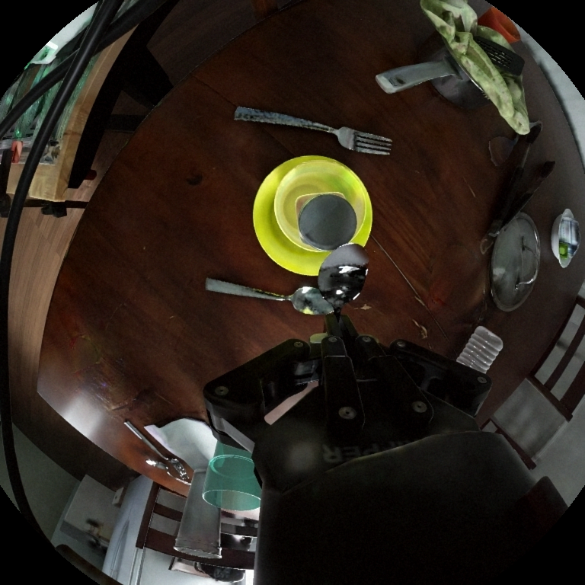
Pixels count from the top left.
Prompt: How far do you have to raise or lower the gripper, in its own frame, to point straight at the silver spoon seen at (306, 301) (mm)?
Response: For the arm to point straight at the silver spoon seen at (306, 301), its up/down shift in the gripper frame is 27 mm down.

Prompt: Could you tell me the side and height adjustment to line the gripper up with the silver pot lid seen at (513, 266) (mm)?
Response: Needs 370 mm right and 26 mm up to point at the silver pot lid seen at (513, 266).

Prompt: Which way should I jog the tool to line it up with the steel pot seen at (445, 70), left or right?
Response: Right, as far as I can tell.

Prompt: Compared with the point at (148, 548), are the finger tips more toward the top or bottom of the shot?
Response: The finger tips are nearer the top of the shot than the point at (148, 548).

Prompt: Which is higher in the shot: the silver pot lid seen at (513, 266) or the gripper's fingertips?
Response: In the shot, the silver pot lid seen at (513, 266) appears higher than the gripper's fingertips.

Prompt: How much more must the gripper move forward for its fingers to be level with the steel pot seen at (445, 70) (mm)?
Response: About 68 mm.

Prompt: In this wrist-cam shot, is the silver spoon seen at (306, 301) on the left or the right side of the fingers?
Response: Left!

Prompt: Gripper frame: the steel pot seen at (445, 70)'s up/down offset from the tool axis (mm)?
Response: 272 mm up in the tool frame.

